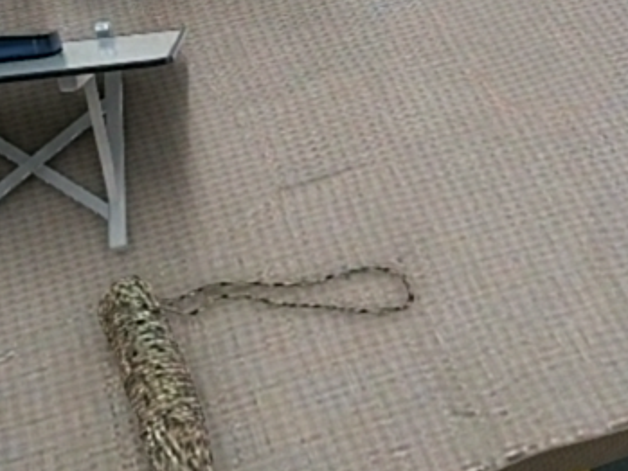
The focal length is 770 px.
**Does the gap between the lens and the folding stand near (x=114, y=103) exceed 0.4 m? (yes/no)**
Yes.

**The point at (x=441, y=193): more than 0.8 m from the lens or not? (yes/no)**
No.

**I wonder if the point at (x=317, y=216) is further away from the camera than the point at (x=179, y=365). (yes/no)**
Yes.

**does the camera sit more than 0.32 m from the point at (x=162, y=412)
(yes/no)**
Yes.

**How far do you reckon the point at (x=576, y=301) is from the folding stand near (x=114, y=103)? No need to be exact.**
Approx. 0.43 m.

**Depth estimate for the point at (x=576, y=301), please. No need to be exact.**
Approx. 0.61 m.

